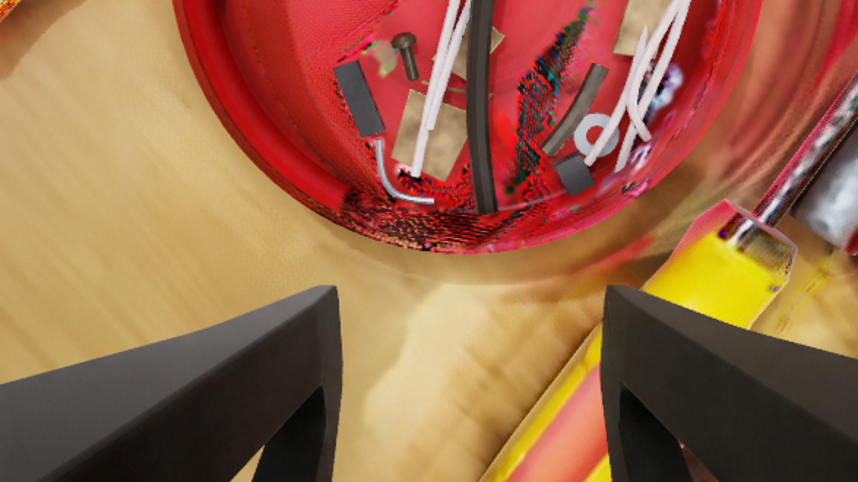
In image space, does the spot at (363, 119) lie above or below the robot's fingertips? above
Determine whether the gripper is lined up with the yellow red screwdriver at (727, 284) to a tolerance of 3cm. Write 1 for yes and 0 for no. 0
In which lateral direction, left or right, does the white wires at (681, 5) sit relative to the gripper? right
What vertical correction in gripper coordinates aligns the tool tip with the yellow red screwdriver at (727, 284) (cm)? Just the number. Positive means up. -2.6
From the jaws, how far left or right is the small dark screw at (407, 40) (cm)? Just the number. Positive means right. -1.3
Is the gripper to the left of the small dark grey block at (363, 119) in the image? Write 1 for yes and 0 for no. 0
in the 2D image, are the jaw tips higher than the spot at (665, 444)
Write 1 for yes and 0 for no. 1
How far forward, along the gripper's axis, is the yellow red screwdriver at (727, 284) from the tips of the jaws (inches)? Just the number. 2.4
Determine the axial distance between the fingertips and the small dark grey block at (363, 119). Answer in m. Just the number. 0.084
